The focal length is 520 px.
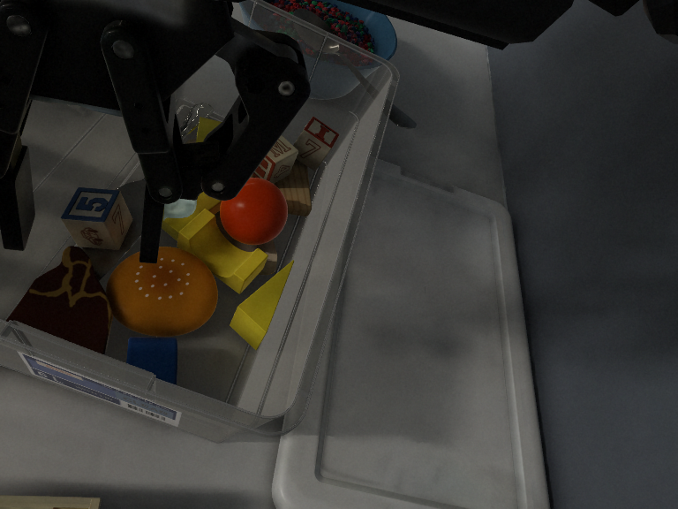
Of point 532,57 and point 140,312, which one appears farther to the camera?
point 532,57

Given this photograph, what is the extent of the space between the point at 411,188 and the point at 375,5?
451mm

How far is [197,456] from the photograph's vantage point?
316mm

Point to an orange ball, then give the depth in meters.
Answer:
(247, 225), 0.376 meters

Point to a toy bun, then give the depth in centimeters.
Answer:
(178, 279), 35.6 centimeters

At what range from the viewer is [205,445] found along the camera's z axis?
1.054 feet

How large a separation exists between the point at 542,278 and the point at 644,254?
111mm

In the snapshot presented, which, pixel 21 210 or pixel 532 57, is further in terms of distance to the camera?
pixel 532 57

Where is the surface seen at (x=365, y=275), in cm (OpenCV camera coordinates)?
(2.2, 1.7, 43.1)

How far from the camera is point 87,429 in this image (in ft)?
1.00

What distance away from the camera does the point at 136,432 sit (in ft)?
1.02

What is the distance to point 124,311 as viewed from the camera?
1.100 ft

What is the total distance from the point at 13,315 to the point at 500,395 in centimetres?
34.6

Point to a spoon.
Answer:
(399, 117)

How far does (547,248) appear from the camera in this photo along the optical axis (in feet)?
1.54

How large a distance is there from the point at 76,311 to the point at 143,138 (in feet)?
0.65

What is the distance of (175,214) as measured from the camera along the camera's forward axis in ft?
0.67

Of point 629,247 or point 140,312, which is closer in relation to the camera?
point 140,312

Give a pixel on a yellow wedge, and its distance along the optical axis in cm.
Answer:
(249, 311), 34.7 cm

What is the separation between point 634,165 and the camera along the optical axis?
0.40 meters

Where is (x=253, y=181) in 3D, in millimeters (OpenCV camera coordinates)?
(-63, -54, 384)

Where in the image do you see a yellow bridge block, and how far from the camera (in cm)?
(237,269), 37.7 cm
